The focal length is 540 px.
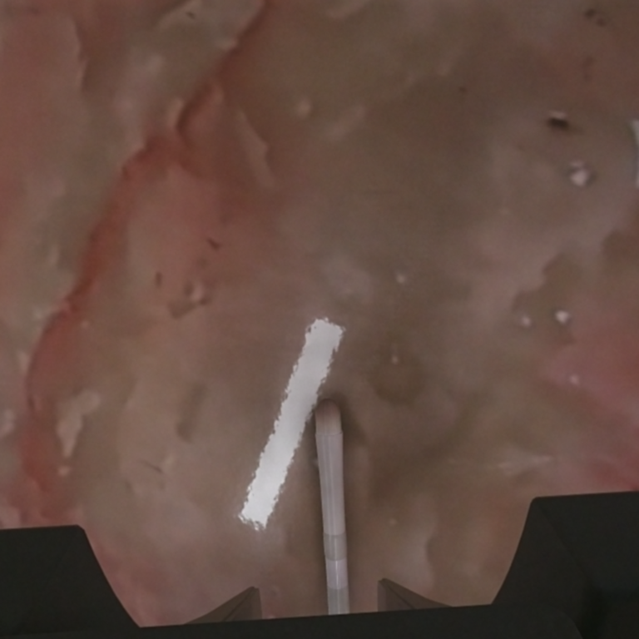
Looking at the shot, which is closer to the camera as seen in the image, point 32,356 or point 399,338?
point 399,338

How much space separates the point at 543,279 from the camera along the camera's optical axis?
152 millimetres

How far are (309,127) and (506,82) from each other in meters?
0.06

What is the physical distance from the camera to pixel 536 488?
157 millimetres

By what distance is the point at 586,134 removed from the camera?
0.475 ft

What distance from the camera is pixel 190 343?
19.8 cm

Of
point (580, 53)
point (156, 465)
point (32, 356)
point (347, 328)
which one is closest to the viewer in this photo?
point (580, 53)

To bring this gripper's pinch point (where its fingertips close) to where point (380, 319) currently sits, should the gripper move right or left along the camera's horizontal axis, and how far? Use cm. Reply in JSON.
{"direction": "right", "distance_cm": 2.0}

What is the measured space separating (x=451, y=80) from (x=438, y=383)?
9.0cm

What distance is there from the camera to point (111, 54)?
0.659 feet

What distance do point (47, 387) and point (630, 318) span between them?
216 mm

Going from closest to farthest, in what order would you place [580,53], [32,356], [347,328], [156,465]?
[580,53]
[347,328]
[156,465]
[32,356]

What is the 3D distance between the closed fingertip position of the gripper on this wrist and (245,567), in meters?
0.06

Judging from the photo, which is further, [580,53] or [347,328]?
[347,328]

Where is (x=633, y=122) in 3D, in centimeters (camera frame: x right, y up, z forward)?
(8.2, 5.1, 14.1)

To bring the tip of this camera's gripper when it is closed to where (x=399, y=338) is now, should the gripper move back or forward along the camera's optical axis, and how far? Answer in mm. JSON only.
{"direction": "forward", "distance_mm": 21}

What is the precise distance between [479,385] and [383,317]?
0.116 ft

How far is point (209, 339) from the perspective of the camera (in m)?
0.20

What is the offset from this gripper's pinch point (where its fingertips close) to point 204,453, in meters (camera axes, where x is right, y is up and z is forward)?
(-0.043, 0.027, 0.052)

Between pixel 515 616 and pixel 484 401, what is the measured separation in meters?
0.13

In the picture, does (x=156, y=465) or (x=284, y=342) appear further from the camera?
(x=156, y=465)

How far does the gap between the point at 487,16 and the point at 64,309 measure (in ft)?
0.61

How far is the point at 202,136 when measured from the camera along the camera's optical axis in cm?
18.9

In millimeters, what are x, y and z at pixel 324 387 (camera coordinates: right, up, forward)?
(2, -23, 179)

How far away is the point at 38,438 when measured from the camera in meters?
0.23

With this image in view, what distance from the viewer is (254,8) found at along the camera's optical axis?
178 millimetres

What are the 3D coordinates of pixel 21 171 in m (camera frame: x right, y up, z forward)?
(-0.123, 0.061, 0.223)
